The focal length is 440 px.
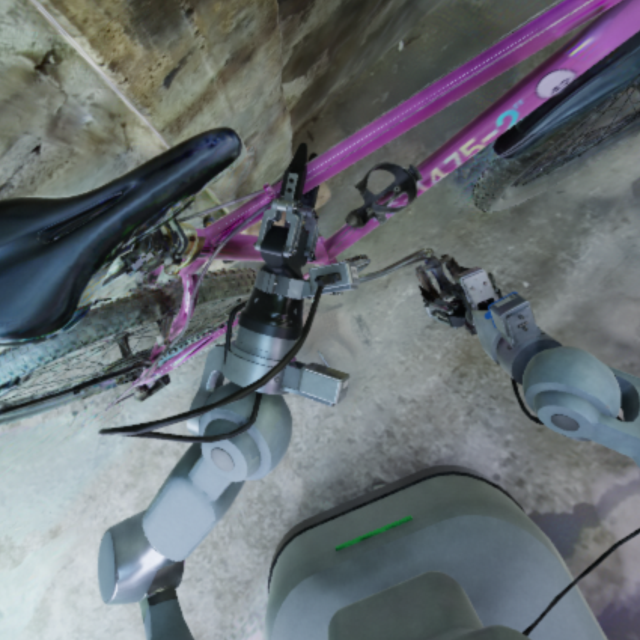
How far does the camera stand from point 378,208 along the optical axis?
2.057 feet

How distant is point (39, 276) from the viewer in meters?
0.309

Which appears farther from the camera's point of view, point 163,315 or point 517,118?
point 163,315

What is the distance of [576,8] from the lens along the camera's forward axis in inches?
14.86

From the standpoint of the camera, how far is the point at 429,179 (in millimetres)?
650

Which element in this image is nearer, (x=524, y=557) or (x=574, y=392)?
(x=574, y=392)

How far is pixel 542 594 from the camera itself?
0.973m

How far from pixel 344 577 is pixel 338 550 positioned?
4.5 cm

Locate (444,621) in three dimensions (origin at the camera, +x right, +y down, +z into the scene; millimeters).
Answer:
(131, 340, 685)

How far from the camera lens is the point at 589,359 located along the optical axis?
617 millimetres

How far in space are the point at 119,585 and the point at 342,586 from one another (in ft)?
1.517

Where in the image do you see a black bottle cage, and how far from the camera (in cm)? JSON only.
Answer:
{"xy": [359, 214], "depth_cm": 73.3}

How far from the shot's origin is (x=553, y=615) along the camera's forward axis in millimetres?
975

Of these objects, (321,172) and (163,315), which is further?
(163,315)

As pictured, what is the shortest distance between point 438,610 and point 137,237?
0.619 m

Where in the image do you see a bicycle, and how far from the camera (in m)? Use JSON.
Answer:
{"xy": [51, 303], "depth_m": 0.319}

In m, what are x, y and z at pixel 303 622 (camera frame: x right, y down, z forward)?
(-0.057, 0.517, 0.970)

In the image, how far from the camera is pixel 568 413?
60.3 cm

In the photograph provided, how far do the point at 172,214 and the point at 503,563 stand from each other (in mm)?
889
